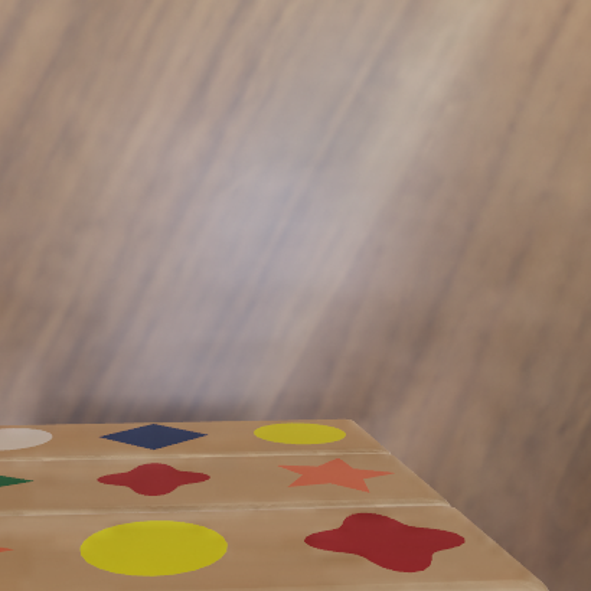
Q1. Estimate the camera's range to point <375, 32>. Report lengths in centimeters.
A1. 15.5

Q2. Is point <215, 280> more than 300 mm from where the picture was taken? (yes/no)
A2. No.

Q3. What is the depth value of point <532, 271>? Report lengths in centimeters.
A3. 16.3

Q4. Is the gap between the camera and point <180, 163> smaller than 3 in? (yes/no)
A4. No.

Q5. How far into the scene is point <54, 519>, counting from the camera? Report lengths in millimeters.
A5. 68

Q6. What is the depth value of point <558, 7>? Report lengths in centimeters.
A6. 16.1

